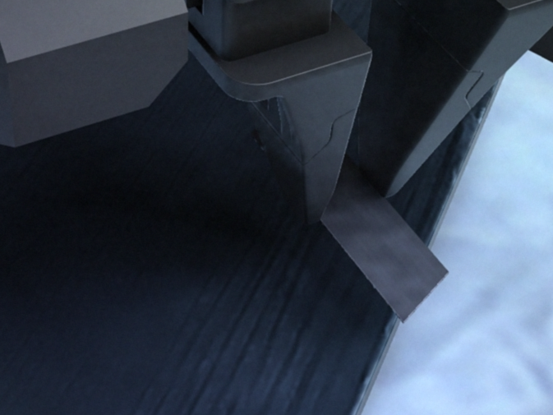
> What's the distance to the small grey strip at column 389, row 255 from the camera position?
Its depth is about 35.6 cm.
> Which one's nearer, the point at column 185, row 57 or the point at column 63, row 241?
The nearer one is the point at column 185, row 57.
> Estimate depth: the point at column 225, row 325.
It's roughly 36.4 cm from the lens.
> How far are the small grey strip at column 389, row 255 and the point at column 225, row 325 from each other?
That's roughly 4.2 cm.
> Measure the straight-line distance from the point at column 420, row 235 to the point at column 134, row 394.
It comes to 8.7 cm.
> From this vantage point, how far off is the point at column 411, row 160?
35.8 cm, roughly.
> What depth would a depth sensor at the camera report for the point at column 118, row 161?
The point at column 118, row 161 sits about 40.5 cm away.
